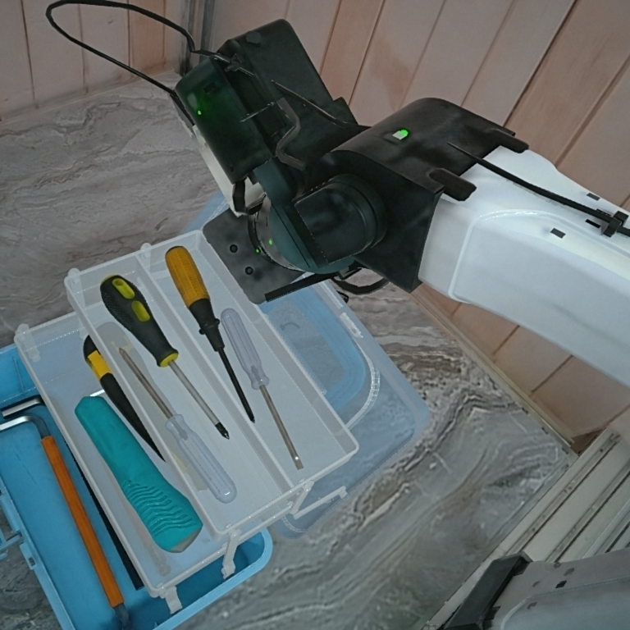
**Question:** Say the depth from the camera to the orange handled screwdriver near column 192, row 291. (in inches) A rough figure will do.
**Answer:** 21 inches

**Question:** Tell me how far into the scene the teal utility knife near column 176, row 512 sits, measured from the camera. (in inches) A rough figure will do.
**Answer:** 19 inches

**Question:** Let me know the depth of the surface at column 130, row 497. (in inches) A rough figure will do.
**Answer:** 20 inches

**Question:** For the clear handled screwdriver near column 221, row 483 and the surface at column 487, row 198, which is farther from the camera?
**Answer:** The clear handled screwdriver near column 221, row 483

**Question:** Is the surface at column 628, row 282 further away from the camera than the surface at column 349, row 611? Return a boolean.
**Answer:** False

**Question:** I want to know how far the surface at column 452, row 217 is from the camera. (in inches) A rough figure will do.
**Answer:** 11 inches

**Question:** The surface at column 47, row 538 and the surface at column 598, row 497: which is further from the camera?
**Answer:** The surface at column 598, row 497

